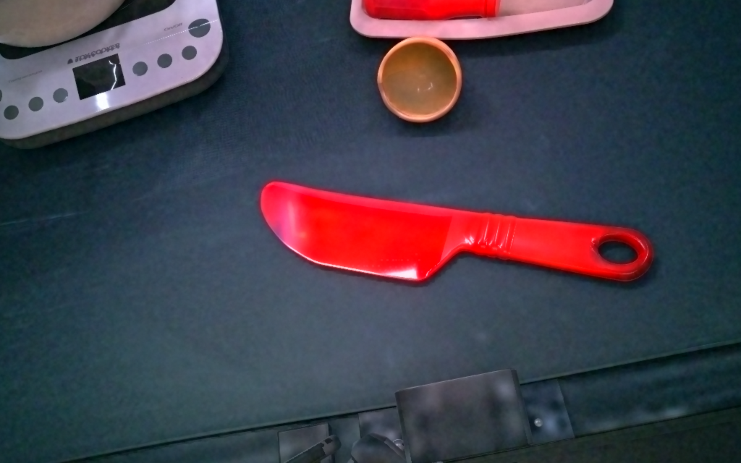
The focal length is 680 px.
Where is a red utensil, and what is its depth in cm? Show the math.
Position in the image: (397, 232)
Edge pixels: (266, 220), (646, 271)
Apparent size = sqrt((646 - 266)**2 + (271 - 220)**2) = 383 px
Physical size ~ 18.1 cm
Depth = focal length * physical size / apparent size = 680 * 18.1 / 383 = 32.1 cm
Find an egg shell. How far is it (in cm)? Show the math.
Position in the image: (435, 73)
Edge pixels: (419, 36), (419, 122)
Apparent size = 122 - 36 = 86 px
Physical size ~ 4.4 cm
Depth = focal length * physical size / apparent size = 680 * 4.4 / 86 = 34.8 cm
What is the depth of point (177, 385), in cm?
31.2
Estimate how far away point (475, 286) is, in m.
0.31
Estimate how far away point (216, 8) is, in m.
0.39
